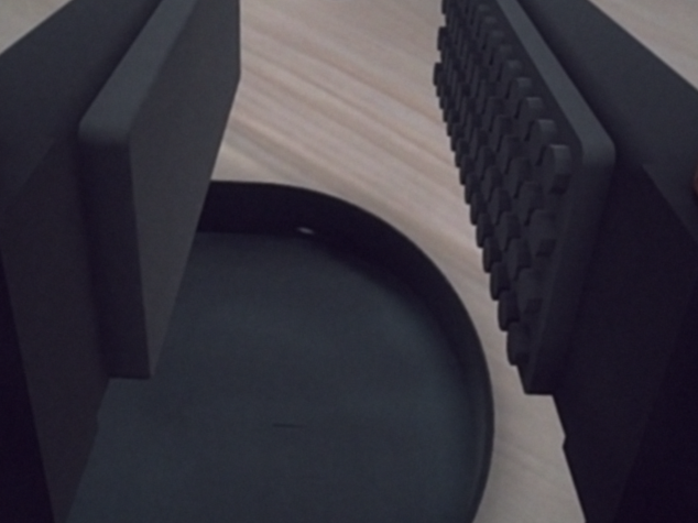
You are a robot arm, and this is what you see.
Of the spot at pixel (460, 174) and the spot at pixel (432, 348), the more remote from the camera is the spot at pixel (432, 348).
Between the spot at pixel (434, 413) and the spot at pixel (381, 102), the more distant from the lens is the spot at pixel (381, 102).
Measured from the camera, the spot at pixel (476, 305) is 303mm away.
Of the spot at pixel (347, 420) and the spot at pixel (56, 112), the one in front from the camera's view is the spot at pixel (56, 112).
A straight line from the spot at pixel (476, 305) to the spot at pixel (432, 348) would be 25mm long.
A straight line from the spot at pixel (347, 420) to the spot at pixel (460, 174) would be 205mm long.
